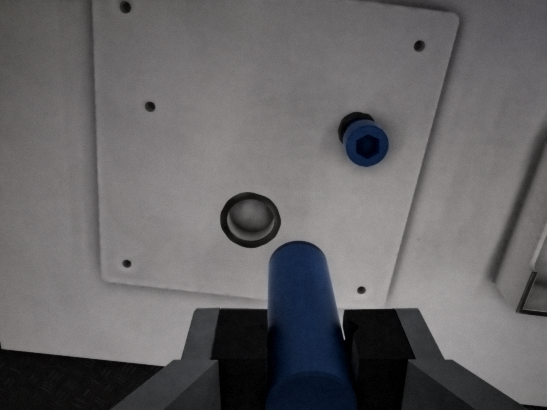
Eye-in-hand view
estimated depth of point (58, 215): 17.6 cm
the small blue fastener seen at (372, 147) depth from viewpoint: 14.0 cm
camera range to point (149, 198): 16.3 cm
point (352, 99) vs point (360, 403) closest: point (360, 403)
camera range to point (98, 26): 14.1 cm
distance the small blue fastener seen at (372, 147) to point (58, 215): 12.0 cm
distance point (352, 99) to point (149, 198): 7.8 cm
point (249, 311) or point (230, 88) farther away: point (230, 88)
